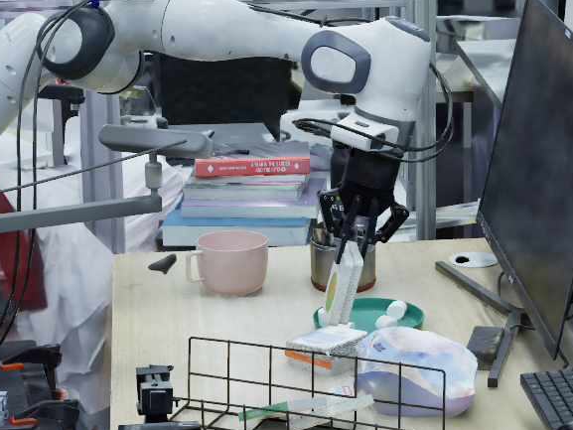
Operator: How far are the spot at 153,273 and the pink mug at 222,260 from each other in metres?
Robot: 0.22 m
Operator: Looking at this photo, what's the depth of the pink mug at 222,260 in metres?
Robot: 3.54 m
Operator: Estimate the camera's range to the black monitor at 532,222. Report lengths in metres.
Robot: 3.31 m
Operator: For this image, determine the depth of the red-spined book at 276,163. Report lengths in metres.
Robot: 4.00 m
